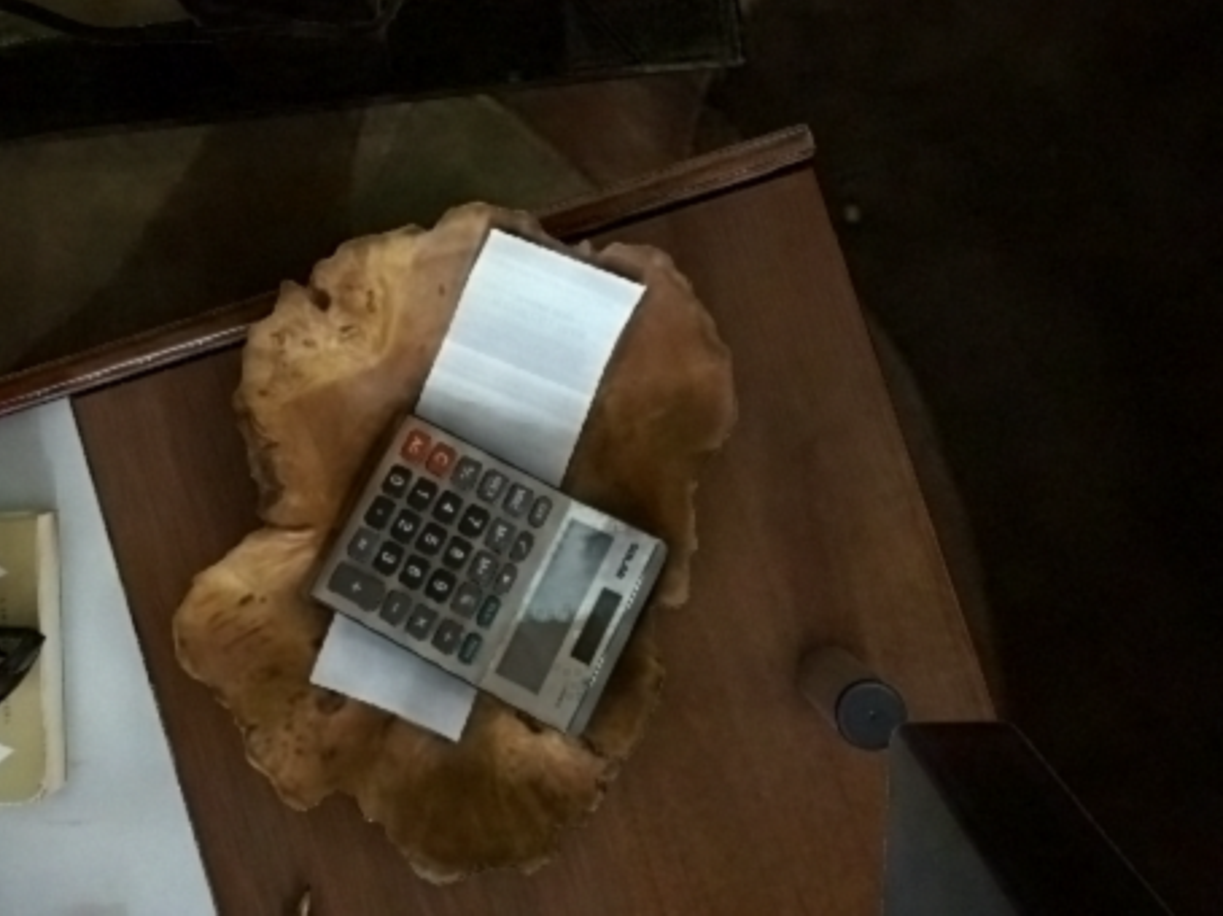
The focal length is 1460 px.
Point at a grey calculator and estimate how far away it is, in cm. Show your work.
Position in the image: (529, 610)
Edge pixels: (356, 505), (624, 643)
Span in pixels = √((624 − 356)² + (643 − 505)²) = 301 px
Physical span ≈ 14.2 cm
Depth = focal length × physical span ÷ span in pixels = 1460 × 14.2 ÷ 301 = 68.9 cm
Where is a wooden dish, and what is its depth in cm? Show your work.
Position in the image: (394, 284)
Edge pixels: (369, 819), (535, 218)
Span in pixels = √((535 − 369)² + (819 − 218)²) = 624 px
Physical span ≈ 29.2 cm
Depth = focal length × physical span ÷ span in pixels = 1460 × 29.2 ÷ 624 = 68.3 cm
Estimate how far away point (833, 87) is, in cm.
114.4
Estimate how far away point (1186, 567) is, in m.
1.107
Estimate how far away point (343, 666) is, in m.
0.700
